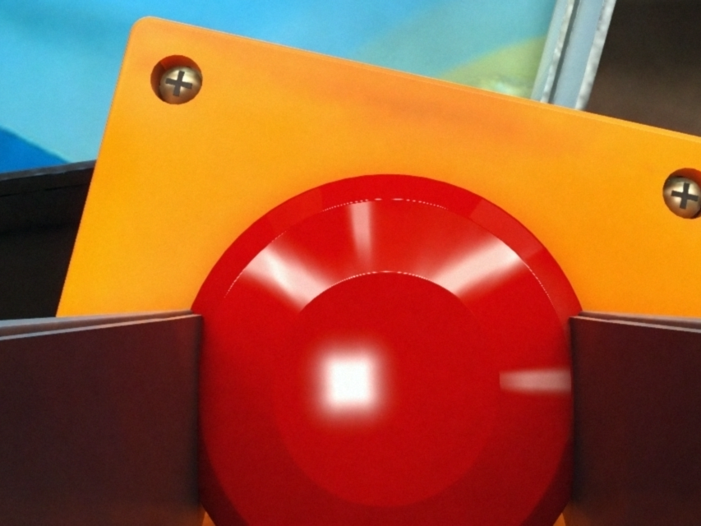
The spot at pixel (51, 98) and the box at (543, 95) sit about 17 cm from each other.
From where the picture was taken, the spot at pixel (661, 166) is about 10 cm away.
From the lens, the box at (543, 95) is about 26 cm away.
